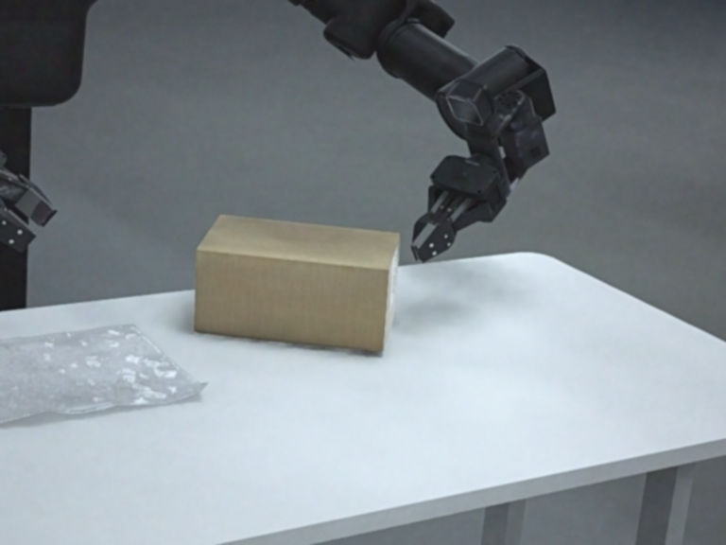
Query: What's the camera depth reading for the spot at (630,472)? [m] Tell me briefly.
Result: The spot at (630,472) sits about 1.70 m away.
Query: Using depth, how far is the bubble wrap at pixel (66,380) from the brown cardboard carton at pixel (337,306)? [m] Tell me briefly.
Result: I'd say 0.33 m.
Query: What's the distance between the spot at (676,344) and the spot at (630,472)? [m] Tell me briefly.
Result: Just about 0.37 m.
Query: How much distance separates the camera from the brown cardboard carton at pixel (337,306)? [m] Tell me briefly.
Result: The camera is 1.88 m from the brown cardboard carton at pixel (337,306).
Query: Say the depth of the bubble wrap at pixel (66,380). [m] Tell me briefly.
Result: About 1.73 m.
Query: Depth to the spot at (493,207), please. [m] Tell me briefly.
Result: The spot at (493,207) sits about 1.99 m away.
